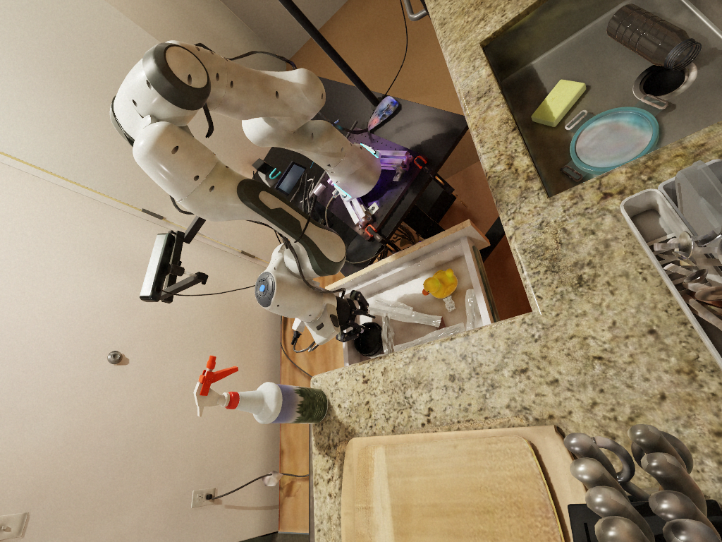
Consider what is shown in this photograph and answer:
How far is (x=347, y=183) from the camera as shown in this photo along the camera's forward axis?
3.487 feet

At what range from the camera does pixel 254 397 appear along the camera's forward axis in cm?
71.9

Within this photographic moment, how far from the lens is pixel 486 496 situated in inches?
21.45

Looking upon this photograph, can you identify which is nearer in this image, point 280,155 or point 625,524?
point 625,524

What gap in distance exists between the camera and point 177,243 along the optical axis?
1.14 metres

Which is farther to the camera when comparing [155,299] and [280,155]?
[280,155]

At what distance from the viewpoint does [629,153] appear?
29.03 inches

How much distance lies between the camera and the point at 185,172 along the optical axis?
1.932ft

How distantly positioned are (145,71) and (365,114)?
35.77 inches

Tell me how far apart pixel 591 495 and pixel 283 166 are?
157.0cm

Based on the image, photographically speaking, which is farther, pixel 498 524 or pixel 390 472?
pixel 390 472

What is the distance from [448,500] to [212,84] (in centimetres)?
86.5

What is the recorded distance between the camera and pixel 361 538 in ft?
2.13

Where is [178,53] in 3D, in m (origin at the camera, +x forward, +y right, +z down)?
(0.553, -0.289, -0.342)

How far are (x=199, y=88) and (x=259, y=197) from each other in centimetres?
19.4

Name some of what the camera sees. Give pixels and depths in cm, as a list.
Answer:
- spray bottle [280,402]: 73.6 cm
- dark brown bottle [647,26]: 74.3 cm
- container lid [612,147]: 76.3 cm
- translucent plastic strip [408,315]: 92.3 cm

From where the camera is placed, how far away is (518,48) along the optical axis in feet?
3.07

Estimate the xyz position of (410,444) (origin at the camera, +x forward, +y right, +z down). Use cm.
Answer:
(64.8, 9.2, 32.1)
